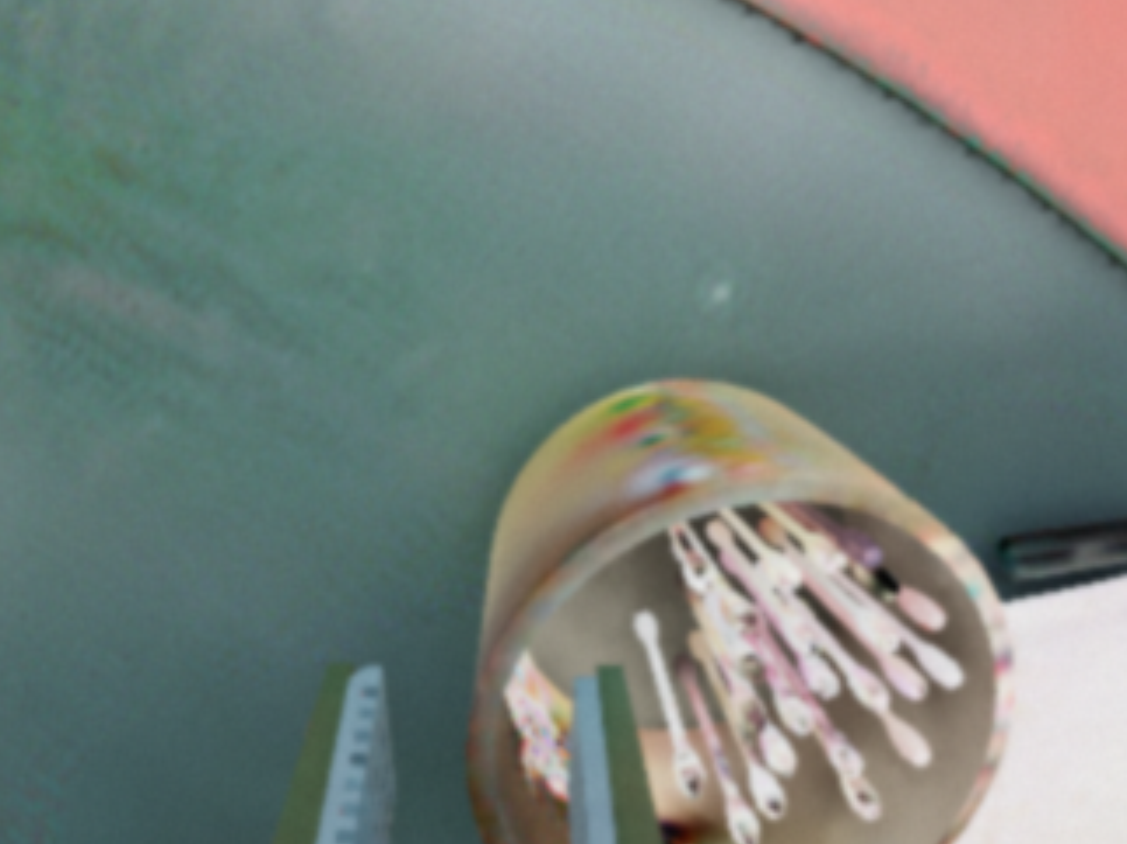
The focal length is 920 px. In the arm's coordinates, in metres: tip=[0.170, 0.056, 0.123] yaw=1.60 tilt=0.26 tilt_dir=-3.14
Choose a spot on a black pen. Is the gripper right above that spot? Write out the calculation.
Black pen: at (1016, 551)
Where the gripper would land: (480, 639)
Offset right in the picture: about 0.121 m
Offset up in the picture: about 0.003 m
Picture right, in the arm's axes = (cos(yaw), sin(yaw)) = (cos(1.60), sin(1.60)) = (-0.029, 1.000)
Picture up, in the arm's axes = (-sin(yaw), cos(yaw)) = (-1.000, -0.029)
Move = offset right * picture right + offset up * picture up = 0.121 * (-0.029, 1.000) + 0.003 * (-1.000, -0.029) = (-0.007, 0.121) m
New position = tip + move = (0.170, 0.056) + (-0.007, 0.121) = (0.163, 0.177) m
Distance to move = sqrt((-0.007)^2 + 0.121^2) = 0.121 m
Lined up (within 0.02 m)? 0.121 >= 0.02, so no
